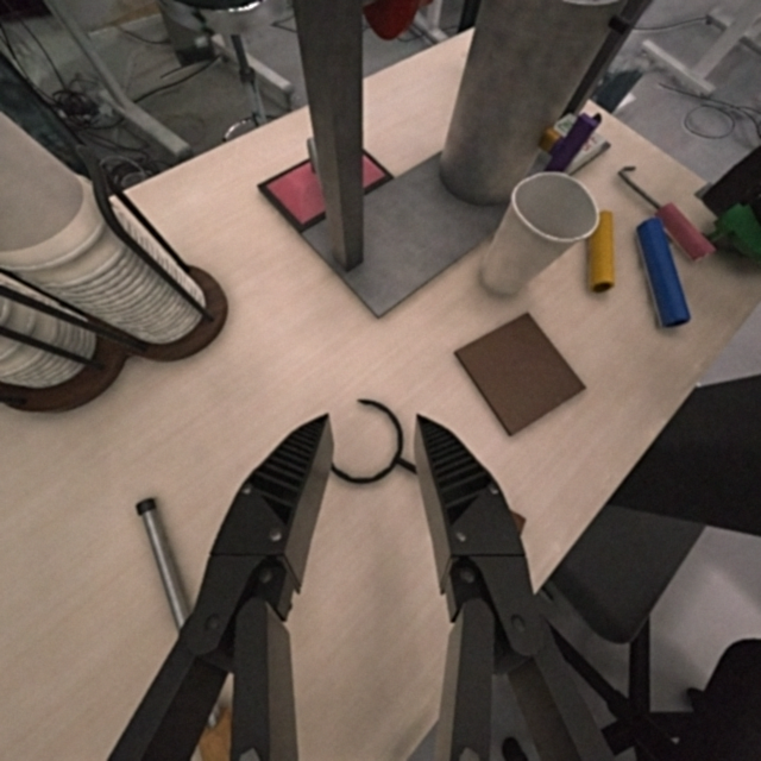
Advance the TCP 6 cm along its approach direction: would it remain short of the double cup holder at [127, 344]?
yes
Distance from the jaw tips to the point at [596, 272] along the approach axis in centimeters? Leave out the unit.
21.8
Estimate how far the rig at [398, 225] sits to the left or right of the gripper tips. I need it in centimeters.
2.6 to the right
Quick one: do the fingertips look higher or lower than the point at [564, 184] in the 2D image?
lower
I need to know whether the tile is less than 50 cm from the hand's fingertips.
yes
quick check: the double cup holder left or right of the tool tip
left
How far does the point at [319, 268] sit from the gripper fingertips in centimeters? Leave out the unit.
23.2
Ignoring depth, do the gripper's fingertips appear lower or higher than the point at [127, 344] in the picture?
lower
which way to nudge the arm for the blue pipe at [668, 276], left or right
right
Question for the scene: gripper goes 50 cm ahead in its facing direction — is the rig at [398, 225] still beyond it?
no
